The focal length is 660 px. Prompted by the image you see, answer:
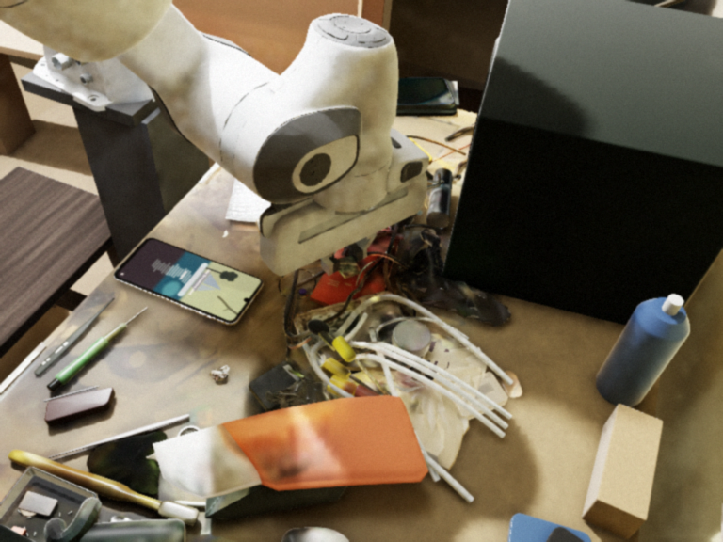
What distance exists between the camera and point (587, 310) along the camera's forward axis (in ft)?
2.54

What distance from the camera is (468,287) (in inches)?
31.03

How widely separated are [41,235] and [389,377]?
0.89m

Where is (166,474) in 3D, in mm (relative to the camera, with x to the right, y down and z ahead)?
(-168, 175, 567)

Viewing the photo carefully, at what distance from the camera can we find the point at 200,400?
0.68m

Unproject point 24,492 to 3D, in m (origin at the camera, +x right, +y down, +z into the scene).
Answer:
(-0.306, 0.201, 0.598)

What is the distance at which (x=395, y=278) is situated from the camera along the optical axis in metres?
0.80

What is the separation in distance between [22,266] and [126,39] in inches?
38.25

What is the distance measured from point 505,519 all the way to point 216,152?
0.42 meters

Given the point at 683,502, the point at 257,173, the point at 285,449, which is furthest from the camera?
the point at 683,502

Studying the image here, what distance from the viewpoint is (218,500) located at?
0.58 metres

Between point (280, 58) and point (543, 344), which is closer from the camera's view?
point (543, 344)

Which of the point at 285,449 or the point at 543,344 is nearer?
the point at 285,449

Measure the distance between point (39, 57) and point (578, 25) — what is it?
1431 millimetres

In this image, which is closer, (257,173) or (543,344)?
(257,173)

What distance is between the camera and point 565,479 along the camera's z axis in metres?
0.64

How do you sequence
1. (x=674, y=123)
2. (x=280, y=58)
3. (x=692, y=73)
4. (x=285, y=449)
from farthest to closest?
(x=280, y=58)
(x=692, y=73)
(x=674, y=123)
(x=285, y=449)

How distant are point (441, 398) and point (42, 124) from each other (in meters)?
1.92

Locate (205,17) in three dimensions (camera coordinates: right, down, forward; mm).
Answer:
(-445, -724, 1882)

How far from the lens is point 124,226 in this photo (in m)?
1.20

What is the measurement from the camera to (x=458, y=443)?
65.4cm

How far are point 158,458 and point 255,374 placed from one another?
0.16 m

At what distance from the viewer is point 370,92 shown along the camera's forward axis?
0.56m
